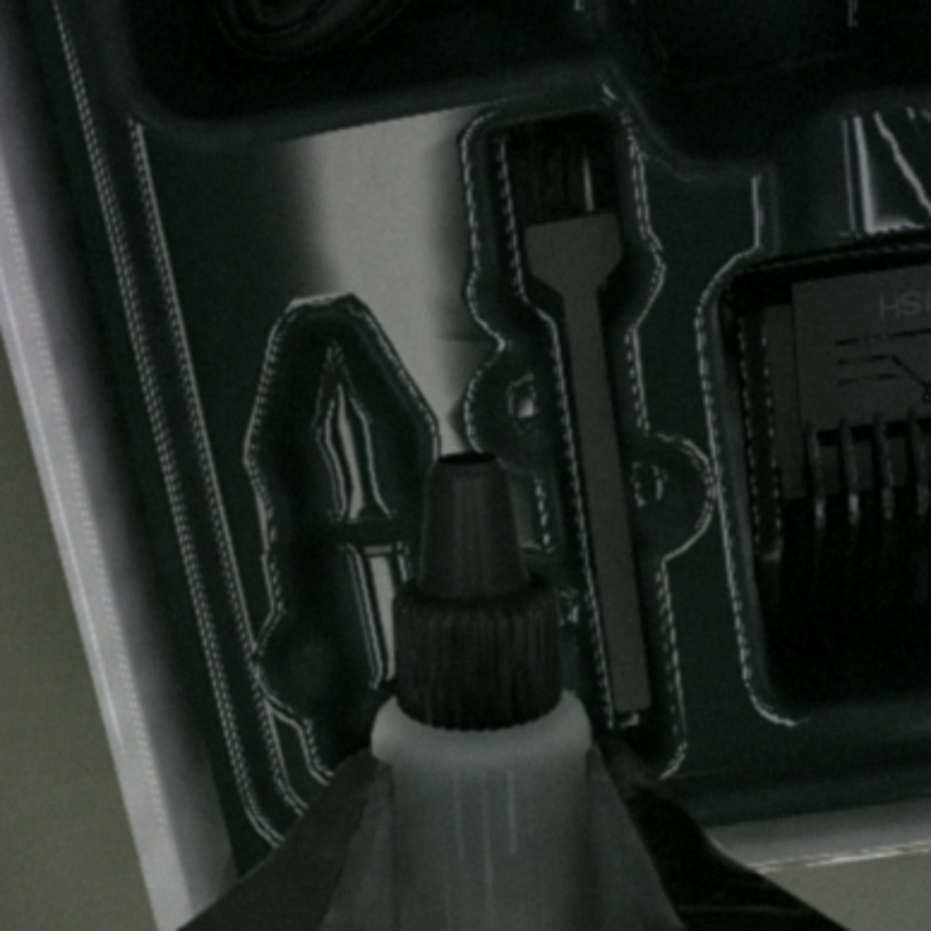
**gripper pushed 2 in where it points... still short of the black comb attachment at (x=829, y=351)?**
yes

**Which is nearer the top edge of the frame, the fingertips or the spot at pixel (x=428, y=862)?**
the fingertips

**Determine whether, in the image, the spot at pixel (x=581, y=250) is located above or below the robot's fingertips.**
above

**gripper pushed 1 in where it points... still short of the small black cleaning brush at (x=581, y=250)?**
yes

